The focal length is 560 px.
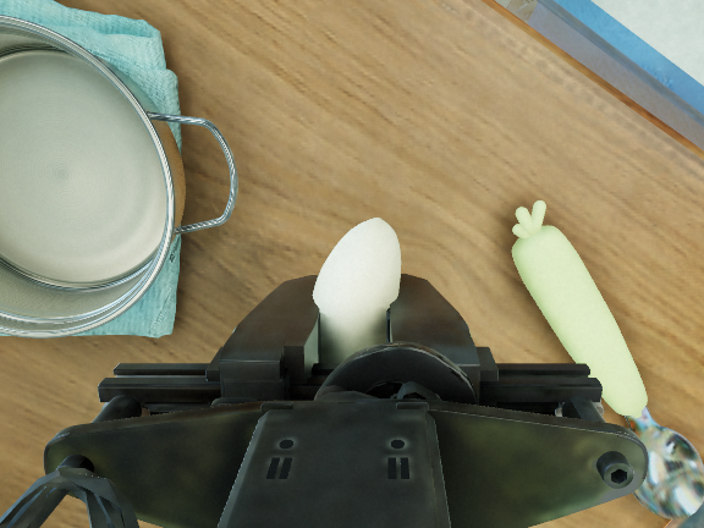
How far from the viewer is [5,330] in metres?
0.194

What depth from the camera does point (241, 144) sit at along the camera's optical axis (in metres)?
0.209

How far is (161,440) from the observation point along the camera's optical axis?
0.095m

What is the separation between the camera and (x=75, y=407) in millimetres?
244

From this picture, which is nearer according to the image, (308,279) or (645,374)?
(308,279)

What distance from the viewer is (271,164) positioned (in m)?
0.210

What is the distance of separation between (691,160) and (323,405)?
180mm

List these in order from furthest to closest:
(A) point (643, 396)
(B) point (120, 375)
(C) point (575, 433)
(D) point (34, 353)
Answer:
(D) point (34, 353) → (A) point (643, 396) → (B) point (120, 375) → (C) point (575, 433)

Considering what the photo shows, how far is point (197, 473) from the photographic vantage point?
0.097m

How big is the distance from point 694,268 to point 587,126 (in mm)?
72

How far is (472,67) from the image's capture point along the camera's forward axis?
19.6cm

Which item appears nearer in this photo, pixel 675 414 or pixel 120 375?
pixel 120 375

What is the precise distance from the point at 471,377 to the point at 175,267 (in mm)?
146

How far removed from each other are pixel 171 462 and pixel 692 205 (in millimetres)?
201

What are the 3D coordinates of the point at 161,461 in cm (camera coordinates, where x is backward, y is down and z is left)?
(-9.6, 3.3, 3.2)

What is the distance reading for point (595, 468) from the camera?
0.092 m

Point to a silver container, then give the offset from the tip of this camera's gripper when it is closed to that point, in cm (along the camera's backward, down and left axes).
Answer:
(55,127), offset (-4.5, -6.1, 10.5)

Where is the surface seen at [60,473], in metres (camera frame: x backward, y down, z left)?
(-0.071, 0.025, 0.035)

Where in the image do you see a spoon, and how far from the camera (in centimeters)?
(546, 270), 19.8 centimeters
